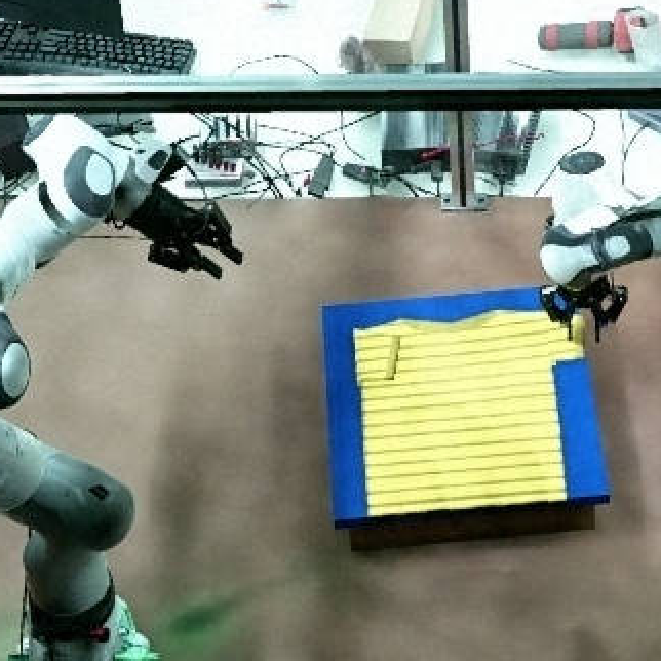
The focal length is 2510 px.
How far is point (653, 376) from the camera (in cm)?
405.0
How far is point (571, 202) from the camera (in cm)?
371.4
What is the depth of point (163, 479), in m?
3.88
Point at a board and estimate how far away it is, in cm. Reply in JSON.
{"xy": [569, 401], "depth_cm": 387.3}
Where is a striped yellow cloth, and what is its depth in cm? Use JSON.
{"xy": [485, 376], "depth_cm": 390.6}
